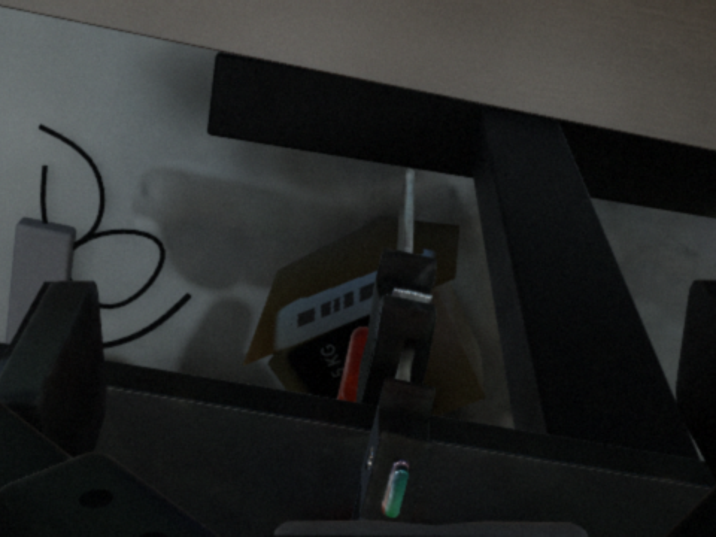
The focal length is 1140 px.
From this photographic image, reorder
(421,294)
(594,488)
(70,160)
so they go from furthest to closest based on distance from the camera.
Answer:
(70,160) → (421,294) → (594,488)

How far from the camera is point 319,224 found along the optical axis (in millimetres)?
1193

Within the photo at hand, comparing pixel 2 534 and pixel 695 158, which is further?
pixel 695 158

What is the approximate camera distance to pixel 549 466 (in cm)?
39.6

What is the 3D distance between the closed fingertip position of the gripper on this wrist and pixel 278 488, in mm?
235

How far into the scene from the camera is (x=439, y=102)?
1058mm

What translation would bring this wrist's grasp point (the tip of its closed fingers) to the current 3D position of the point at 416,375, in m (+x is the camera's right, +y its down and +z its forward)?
(0.017, 0.033, 0.241)

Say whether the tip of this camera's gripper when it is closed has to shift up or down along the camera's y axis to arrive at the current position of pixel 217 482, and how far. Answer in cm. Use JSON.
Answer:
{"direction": "down", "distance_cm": 7.0}

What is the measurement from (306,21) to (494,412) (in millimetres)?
924

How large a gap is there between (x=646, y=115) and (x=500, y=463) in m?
0.134

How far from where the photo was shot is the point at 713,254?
119.1cm

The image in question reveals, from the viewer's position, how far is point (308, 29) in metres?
0.404

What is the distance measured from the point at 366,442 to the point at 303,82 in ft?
2.300

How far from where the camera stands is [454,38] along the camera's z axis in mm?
403

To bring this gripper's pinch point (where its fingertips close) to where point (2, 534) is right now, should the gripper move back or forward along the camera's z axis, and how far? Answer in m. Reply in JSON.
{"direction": "back", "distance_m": 0.079}

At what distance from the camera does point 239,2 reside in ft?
1.317

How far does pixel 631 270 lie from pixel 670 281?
4.2 centimetres

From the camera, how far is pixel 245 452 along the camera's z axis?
0.399 m

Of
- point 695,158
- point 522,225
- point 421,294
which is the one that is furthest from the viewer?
point 695,158

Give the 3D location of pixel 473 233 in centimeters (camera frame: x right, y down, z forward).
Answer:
(12.0, -3.6, 119.1)

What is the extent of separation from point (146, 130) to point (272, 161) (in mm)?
131

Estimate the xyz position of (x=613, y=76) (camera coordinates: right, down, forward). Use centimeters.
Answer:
(9.0, -6.8, 40.6)

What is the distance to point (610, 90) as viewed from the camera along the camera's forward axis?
1.340 feet

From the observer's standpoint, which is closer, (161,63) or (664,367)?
(161,63)

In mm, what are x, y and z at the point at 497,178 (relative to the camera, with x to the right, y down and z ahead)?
(107, -69, 884)

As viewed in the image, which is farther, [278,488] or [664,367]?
[664,367]

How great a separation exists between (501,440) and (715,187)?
750 millimetres
